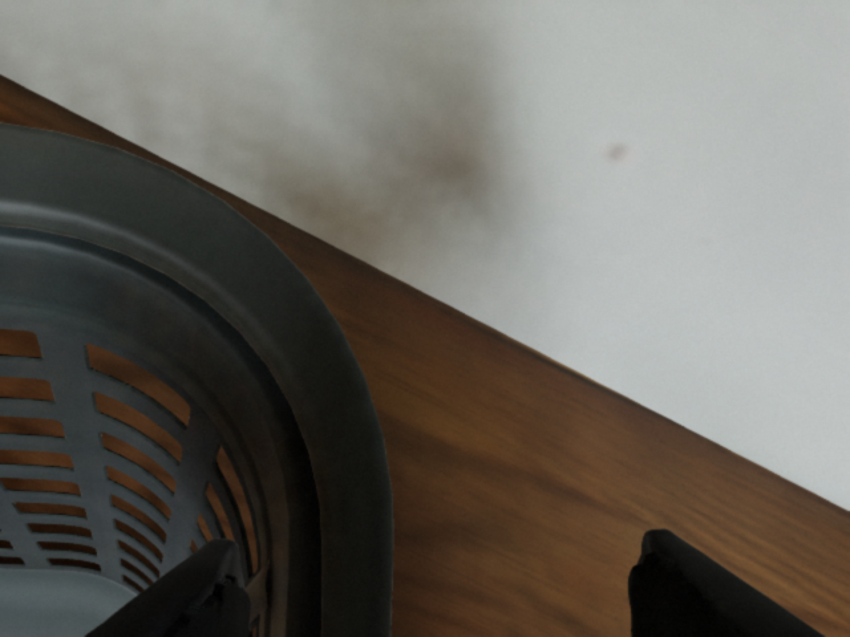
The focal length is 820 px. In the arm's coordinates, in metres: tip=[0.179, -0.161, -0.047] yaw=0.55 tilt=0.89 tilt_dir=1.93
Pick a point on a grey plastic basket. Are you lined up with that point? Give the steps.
Grey plastic basket: pixel (71, 238)
Going straight down, the gripper lands at: (386, 625)
Gap right in the image ≈ -0.060 m
Gap up in the image ≈ 0.064 m
Image right, in the arm's axes = (cos(yaw), sin(yaw)) = (cos(0.55), sin(0.55)) = (0.853, 0.523)
Image up, in the arm's axes = (-sin(yaw), cos(yaw)) = (-0.523, 0.853)
Move = gap right × image right + gap up × image up = -0.060 × (0.853, 0.523) + 0.064 × (-0.523, 0.853) = (-0.085, 0.023) m
Goal = tip + move = (0.179, -0.161) + (-0.085, 0.023) = (0.094, -0.138) m
Length of the move = √((-0.085)² + 0.023²) = 0.088 m
Lined up (within 0.02 m)? 0.088 ≥ 0.02, so no
